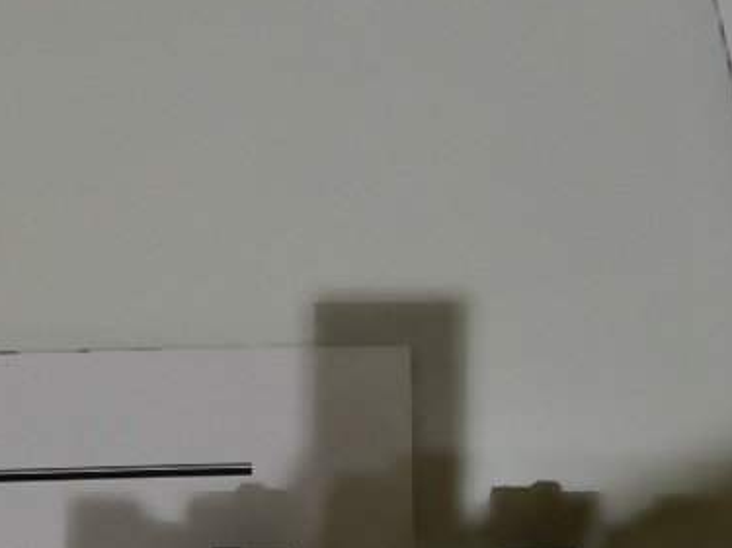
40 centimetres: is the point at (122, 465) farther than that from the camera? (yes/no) No.
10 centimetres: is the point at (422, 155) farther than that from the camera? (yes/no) Yes.
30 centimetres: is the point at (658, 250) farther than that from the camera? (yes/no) No.
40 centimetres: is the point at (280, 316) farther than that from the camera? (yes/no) No.
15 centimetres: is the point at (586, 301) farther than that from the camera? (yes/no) Yes.
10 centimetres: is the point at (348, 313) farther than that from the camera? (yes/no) Yes.
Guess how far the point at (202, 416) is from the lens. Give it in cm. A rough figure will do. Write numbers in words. Nineteen centimetres.
